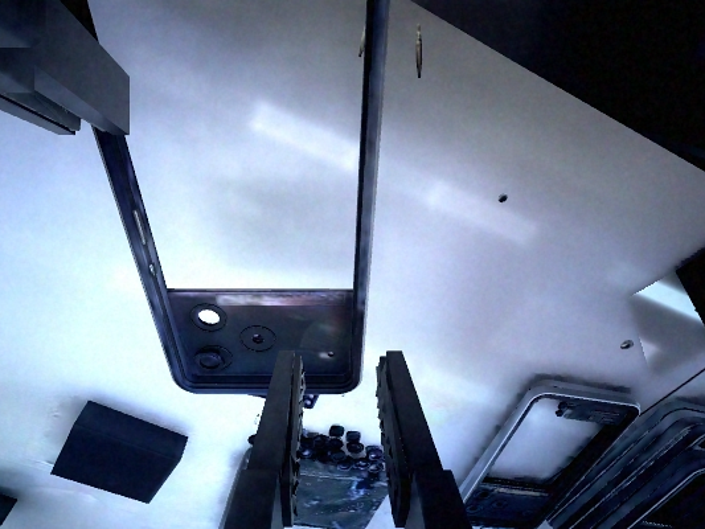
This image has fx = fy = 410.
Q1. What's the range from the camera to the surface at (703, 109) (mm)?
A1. Estimated at 944 mm.

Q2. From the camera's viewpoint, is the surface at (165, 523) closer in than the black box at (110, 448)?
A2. nope

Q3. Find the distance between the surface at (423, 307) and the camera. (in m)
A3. 0.254 m, roughly.

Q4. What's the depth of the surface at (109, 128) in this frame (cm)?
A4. Looks like 10.1 cm.

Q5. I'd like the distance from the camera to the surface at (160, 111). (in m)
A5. Maybe 0.185 m.

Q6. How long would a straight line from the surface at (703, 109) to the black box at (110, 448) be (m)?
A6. The distance is about 1.250 m.

